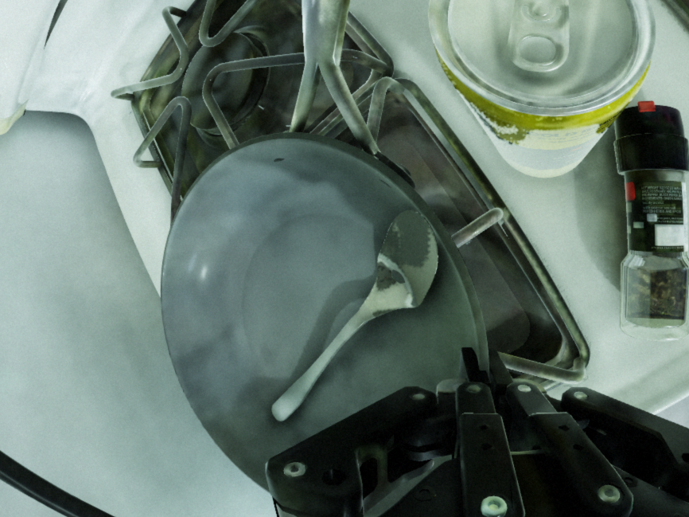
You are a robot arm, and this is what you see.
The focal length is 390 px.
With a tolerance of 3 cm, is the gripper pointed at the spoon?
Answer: No.
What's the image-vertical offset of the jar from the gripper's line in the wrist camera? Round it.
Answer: Up 7 cm.
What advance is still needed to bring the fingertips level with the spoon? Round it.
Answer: 2 cm.
